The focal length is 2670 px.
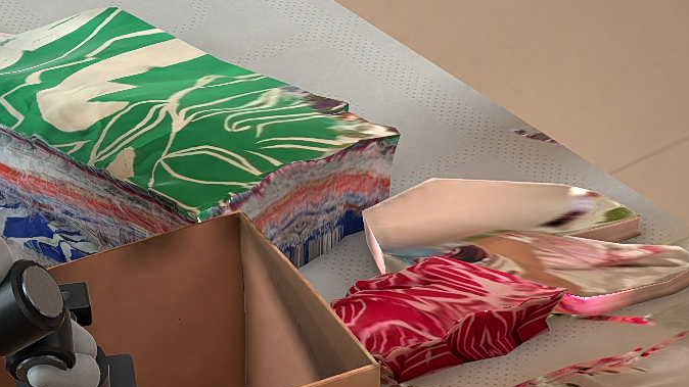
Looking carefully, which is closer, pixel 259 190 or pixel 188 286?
pixel 188 286

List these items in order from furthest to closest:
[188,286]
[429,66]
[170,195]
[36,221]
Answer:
[429,66]
[36,221]
[170,195]
[188,286]

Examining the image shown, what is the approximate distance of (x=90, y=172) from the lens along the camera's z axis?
275.0 centimetres

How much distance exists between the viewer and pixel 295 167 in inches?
106.62

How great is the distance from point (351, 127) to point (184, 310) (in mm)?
375

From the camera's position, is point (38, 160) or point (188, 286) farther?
point (38, 160)

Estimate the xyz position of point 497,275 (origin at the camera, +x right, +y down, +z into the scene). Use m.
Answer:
(0.153, 0.082, 2.670)

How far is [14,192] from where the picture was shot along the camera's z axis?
2867 mm

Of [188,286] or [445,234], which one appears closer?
[188,286]

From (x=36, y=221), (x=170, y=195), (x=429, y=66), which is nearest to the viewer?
(x=170, y=195)

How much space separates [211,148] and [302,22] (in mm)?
522

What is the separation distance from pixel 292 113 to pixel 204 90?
4.35 inches

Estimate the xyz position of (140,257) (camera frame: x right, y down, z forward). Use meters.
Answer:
(-0.187, 0.059, 2.447)

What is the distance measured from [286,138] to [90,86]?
259mm

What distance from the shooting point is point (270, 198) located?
2.691m

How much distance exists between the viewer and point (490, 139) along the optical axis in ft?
9.800

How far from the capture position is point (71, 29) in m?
3.058

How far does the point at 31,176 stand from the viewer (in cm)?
282.7

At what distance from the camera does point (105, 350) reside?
97.58 inches

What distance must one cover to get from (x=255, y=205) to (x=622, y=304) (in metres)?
0.386

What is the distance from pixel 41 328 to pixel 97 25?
3.212ft

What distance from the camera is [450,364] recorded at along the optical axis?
2.630 metres

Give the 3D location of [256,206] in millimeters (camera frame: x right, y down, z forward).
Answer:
(-89, 13, 2680)
